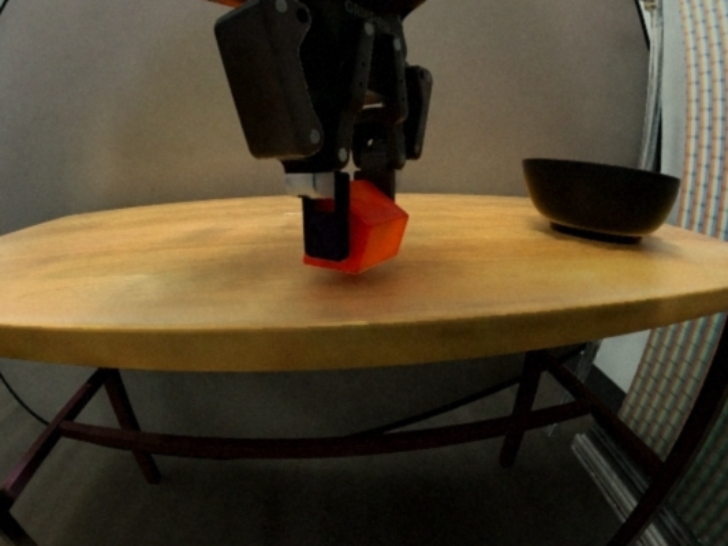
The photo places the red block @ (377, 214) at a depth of 0.154 meters.
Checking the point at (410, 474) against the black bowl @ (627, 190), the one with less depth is the black bowl @ (627, 190).
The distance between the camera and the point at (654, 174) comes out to 0.213 meters.
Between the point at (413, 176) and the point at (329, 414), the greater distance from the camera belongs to the point at (329, 414).
